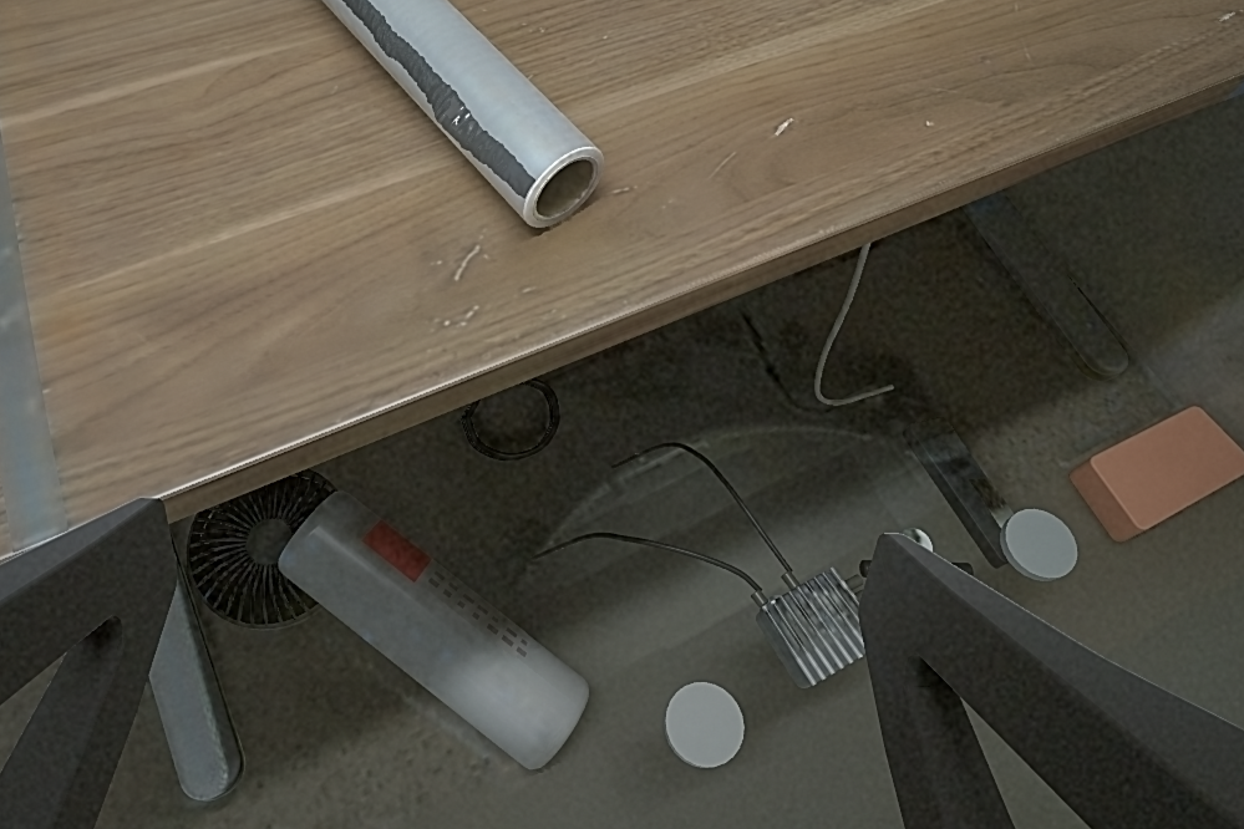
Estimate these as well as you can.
Who is nearer to the camera, the long white roll located at (501, 130) or the flat orange slab located at (1112, 486)?
Answer: The long white roll
The flat orange slab located at (1112, 486) — real length? In mm, please.
Answer: 222 millimetres
